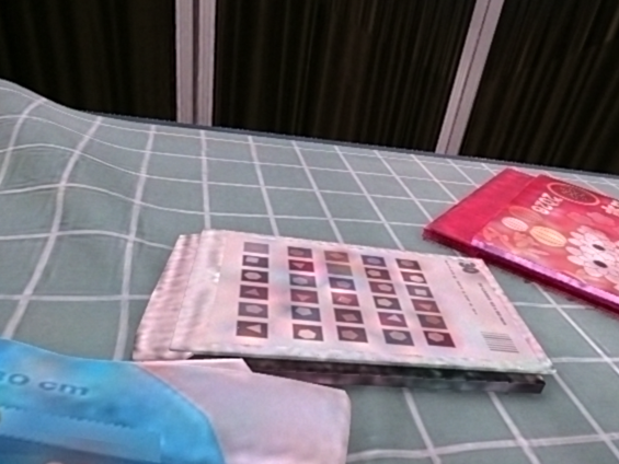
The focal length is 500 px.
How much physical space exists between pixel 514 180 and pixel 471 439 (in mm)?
336

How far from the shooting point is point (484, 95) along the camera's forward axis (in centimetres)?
108.2

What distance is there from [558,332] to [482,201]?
160 millimetres

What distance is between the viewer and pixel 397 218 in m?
0.355

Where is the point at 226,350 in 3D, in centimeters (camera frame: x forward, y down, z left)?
(18.6, 4.4, 3.0)

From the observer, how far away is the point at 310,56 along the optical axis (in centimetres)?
88.4

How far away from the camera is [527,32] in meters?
0.998

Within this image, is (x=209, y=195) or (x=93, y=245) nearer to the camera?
(x=93, y=245)

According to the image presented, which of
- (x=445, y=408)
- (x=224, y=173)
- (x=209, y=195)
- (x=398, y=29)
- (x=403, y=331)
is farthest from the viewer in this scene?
(x=398, y=29)

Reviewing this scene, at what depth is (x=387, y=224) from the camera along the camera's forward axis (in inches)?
13.46

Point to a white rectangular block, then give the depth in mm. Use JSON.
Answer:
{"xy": [210, 285], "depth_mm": 224}

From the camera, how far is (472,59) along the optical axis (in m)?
1.078

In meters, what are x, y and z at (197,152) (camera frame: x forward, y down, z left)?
(0.410, -0.057, 0.082)

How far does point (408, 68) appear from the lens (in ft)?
3.303

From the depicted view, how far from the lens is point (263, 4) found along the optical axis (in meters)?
0.805

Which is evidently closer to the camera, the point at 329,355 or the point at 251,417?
the point at 251,417

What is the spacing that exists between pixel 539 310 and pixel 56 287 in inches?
9.41

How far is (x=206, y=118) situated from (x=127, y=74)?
115 mm
